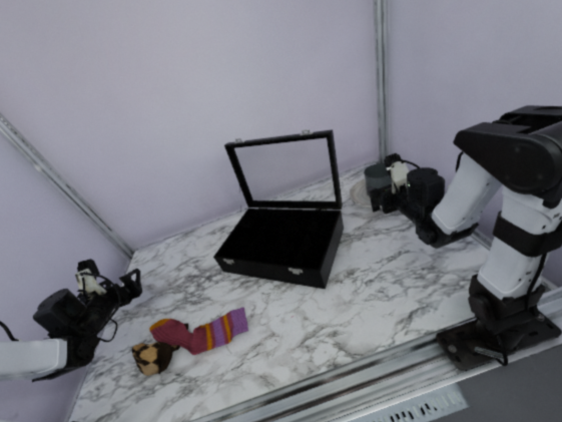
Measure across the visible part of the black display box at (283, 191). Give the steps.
Real size ≈ 42.3 cm
Edge pixels: (274, 280), (289, 135)
Size in the image = √((289 − 274)² + (280 − 135)²) = 146 px
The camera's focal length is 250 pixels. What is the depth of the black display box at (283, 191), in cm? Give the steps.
Distance from the camera = focal length × real size / size in the image = 250 × 42.3 / 146 = 72.4 cm
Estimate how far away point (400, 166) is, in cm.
59.4
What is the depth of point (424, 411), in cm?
43.4
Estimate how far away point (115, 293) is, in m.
0.624
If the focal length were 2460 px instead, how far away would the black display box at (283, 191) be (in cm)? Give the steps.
Distance from the camera = focal length × real size / size in the image = 2460 × 42.3 / 146 = 712.7 cm
